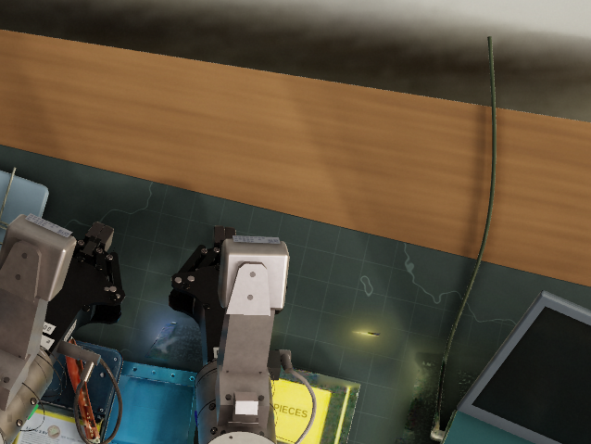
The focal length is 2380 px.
Seen from the camera, the spot at pixel (x=449, y=30) lies at a depth of 2.10 m.
From where the picture was taken, the spot at pixel (x=375, y=25) is about 2.11 m away.
The distance from the camera to the spot at pixel (x=568, y=361) is 1.75 m.
The z-distance from the camera to the spot at pixel (x=383, y=378) is 1.91 m.
The distance from the camera to the spot at pixel (x=277, y=409) is 1.86 m.
Going straight from the spot at pixel (x=568, y=361) to the spot at pixel (x=383, y=378) covers 0.21 m.
